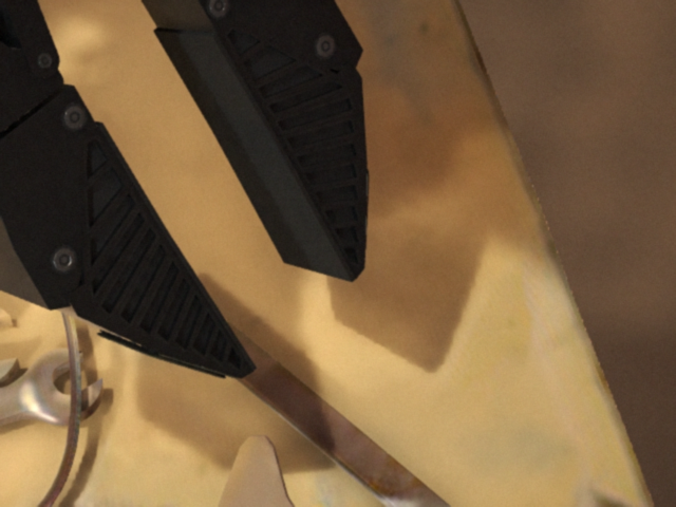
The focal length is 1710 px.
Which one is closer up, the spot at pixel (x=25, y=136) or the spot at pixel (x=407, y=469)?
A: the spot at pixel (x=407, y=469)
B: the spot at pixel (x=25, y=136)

B

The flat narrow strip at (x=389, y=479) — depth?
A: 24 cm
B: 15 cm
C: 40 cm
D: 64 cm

C

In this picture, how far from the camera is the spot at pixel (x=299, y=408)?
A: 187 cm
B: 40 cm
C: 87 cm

B

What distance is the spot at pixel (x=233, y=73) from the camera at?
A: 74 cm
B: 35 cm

B

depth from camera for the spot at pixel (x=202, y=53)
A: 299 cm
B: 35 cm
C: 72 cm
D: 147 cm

B

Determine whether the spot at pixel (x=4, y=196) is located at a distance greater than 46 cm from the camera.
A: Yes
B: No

B

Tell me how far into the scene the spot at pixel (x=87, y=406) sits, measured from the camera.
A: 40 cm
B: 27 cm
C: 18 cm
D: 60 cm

A

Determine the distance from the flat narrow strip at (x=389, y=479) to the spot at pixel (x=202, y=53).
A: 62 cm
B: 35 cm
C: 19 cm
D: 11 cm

D

